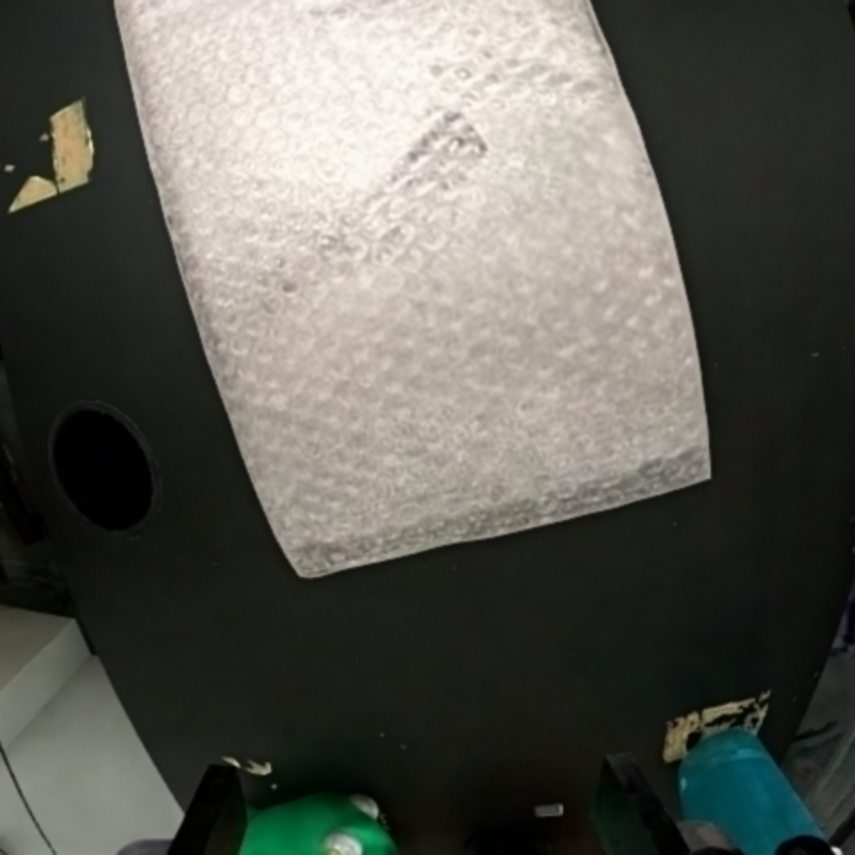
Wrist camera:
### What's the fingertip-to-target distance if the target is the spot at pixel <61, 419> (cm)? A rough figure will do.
The fingertips are 26 cm from the spot at pixel <61, 419>.

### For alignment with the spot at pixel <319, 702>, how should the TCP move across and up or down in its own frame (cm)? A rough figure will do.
The in-plane displacement from the gripper axis to the spot at pixel <319, 702> amounts to 5 cm left and 9 cm down.

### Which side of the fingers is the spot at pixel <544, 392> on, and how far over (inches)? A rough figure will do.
From here, 2 in right.

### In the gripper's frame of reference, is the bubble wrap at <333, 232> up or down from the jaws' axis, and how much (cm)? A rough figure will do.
For the arm to point straight at the bubble wrap at <333, 232>, its up/down shift in gripper coordinates is 16 cm up.

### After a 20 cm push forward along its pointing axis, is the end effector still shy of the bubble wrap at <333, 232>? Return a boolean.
False

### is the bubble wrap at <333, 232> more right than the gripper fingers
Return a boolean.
False

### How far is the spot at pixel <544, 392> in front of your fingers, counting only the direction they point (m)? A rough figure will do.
About 0.10 m along the axis.

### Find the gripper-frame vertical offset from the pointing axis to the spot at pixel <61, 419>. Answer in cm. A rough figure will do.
The up/down move of the end effector in its own frame that lines it up with the spot at pixel <61, 419> is 8 cm up.

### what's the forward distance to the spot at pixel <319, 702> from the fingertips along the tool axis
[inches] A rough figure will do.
7 in along the approach axis.

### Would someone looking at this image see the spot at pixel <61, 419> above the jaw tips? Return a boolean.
True.

